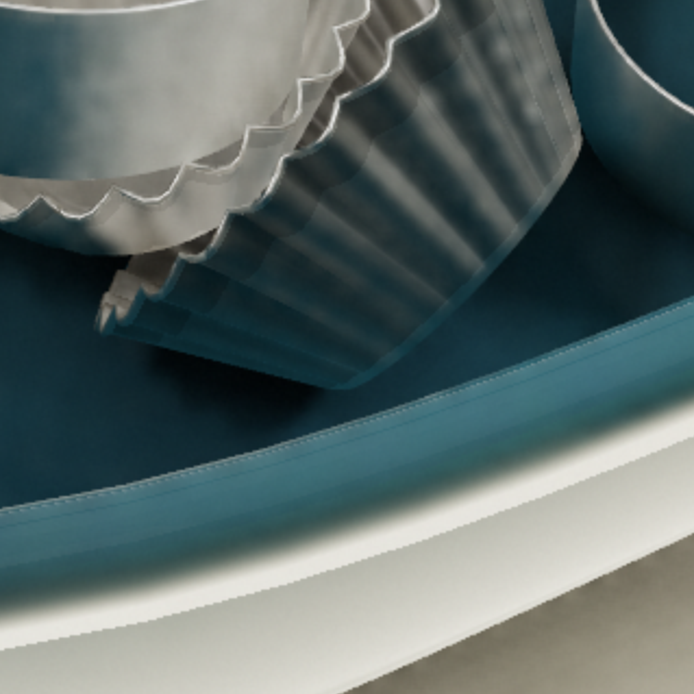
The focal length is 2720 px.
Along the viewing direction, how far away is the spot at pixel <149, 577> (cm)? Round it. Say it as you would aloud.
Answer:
fifteen centimetres
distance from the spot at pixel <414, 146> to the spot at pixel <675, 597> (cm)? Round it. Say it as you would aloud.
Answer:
five centimetres
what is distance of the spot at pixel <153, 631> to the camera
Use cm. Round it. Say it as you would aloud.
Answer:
seventeen centimetres
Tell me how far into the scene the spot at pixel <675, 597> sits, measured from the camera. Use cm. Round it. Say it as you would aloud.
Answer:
twenty-five centimetres
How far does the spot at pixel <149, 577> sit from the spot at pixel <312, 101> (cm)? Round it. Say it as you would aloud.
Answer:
eleven centimetres
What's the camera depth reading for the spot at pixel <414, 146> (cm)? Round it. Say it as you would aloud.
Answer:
twenty-two centimetres
